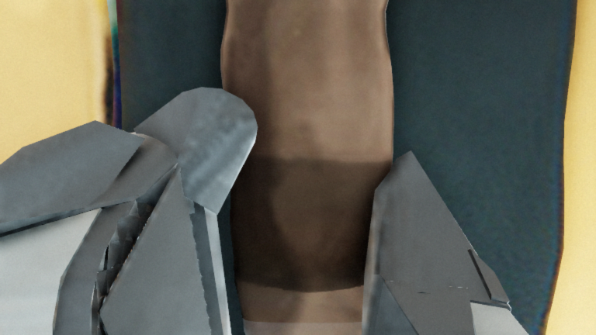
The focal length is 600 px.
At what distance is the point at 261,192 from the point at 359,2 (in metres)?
0.030

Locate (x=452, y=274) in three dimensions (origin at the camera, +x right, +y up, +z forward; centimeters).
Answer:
(1.8, -1.3, 7.2)

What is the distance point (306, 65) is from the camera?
0.081 meters

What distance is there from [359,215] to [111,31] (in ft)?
0.173

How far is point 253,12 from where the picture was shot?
0.080 meters

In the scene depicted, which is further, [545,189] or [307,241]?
[545,189]

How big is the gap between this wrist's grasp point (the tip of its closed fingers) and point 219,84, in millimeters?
28

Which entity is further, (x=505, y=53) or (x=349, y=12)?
(x=505, y=53)

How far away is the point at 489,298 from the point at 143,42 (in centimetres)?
6.8

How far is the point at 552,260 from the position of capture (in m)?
0.128

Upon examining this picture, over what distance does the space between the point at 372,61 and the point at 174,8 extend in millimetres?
36

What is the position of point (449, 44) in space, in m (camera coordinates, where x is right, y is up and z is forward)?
(0.026, 0.021, 0.102)

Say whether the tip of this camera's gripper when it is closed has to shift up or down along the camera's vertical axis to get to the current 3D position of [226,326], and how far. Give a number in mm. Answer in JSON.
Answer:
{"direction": "down", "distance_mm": 20}

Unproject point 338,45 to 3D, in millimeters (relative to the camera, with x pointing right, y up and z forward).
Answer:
(5, 16, 81)

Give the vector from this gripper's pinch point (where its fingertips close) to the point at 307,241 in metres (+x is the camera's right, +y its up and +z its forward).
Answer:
(0.000, -0.007, -0.002)

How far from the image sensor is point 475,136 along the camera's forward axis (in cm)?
11.2

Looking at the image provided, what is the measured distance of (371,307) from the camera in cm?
7.8

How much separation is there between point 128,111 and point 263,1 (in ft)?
0.133

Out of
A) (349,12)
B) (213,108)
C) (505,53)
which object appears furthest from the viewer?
(505,53)

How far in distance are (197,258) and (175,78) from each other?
47 millimetres

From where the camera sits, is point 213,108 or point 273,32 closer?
point 213,108

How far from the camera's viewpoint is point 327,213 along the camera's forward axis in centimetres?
8.9

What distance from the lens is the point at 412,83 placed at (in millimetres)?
106

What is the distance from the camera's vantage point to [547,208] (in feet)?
0.396

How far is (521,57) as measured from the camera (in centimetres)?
10.3

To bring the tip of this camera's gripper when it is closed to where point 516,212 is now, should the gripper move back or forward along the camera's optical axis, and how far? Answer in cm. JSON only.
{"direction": "forward", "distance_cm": 2.8}

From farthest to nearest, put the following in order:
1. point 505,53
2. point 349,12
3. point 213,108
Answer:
point 505,53 → point 349,12 → point 213,108
